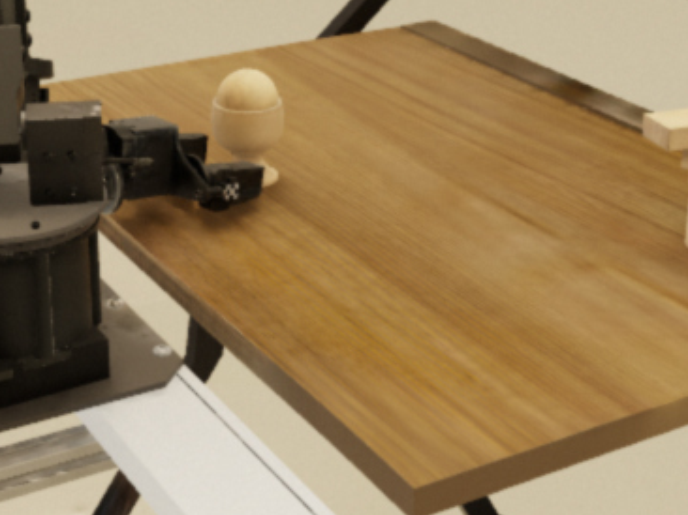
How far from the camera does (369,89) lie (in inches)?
46.81

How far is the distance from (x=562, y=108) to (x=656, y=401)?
0.448 meters

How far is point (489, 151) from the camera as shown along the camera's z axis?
3.497ft

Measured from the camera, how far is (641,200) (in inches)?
38.92

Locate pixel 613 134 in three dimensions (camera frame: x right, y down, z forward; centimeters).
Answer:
(20.3, -9.3, 110.3)

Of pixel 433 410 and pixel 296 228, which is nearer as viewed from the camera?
pixel 433 410

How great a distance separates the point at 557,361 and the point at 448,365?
5.9 cm

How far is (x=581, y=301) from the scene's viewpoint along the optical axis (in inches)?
33.46

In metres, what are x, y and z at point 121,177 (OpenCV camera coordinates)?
(-0.138, -0.049, 0.896)

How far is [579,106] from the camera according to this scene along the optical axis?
116.3 centimetres

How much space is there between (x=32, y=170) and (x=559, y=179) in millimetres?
423

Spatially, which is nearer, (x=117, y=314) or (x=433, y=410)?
(x=433, y=410)

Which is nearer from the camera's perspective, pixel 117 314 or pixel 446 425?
pixel 446 425

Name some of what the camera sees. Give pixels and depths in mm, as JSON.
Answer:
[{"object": "wooden cup", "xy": [250, 140], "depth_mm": 971}, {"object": "rectangular block", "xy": [668, 126], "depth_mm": 860}, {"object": "wooden ball", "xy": [264, 96], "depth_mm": 966}]

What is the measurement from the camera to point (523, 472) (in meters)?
0.711

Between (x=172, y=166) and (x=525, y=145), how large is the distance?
28.7 cm

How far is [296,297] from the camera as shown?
33.27 inches

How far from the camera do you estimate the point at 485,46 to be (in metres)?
1.303
